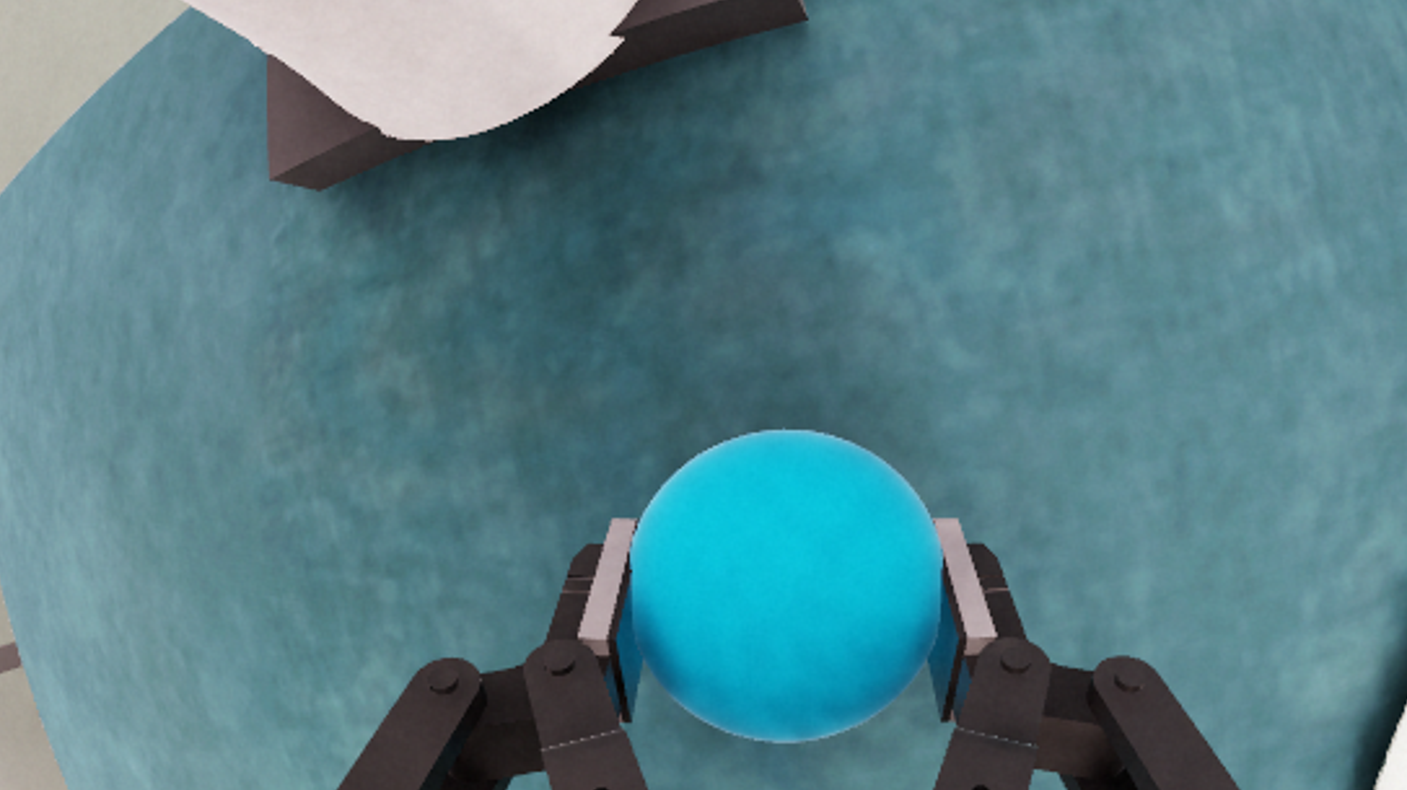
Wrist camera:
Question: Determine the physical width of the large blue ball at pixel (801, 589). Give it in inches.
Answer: 2.1 inches

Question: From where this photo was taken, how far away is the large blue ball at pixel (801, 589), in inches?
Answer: 4.7 inches

